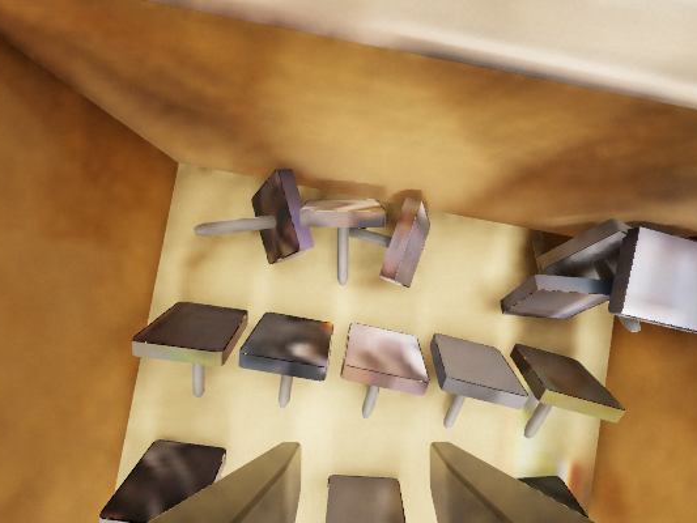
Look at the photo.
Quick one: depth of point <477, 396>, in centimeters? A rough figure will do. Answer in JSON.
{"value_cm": 7}
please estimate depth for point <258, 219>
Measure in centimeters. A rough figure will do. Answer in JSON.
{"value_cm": 7}
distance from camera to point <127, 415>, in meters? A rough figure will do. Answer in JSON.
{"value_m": 0.08}
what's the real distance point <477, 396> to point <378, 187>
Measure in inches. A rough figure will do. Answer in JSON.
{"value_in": 2}
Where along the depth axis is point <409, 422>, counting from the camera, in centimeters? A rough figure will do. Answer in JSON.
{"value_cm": 8}
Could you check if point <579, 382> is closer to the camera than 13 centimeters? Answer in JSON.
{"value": true}
